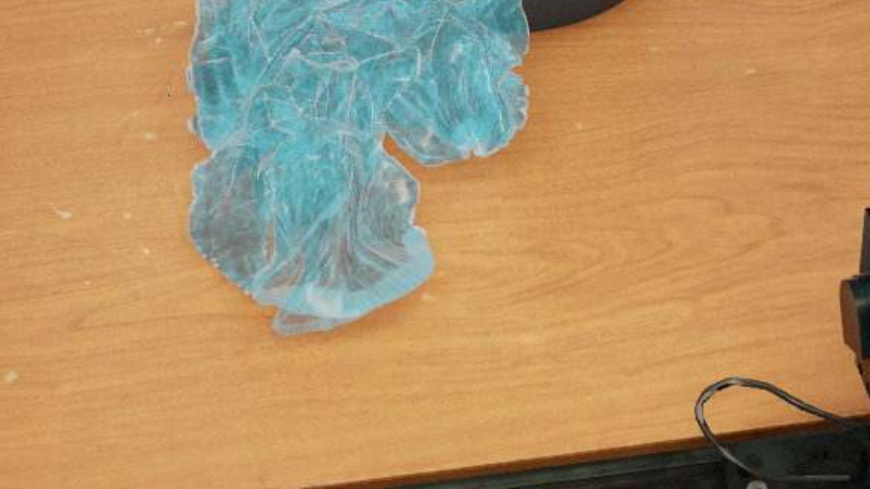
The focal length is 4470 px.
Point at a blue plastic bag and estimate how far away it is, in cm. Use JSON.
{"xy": [326, 254], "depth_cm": 226.2}
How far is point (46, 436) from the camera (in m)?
2.231
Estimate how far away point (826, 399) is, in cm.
227.7
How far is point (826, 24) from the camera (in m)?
2.477
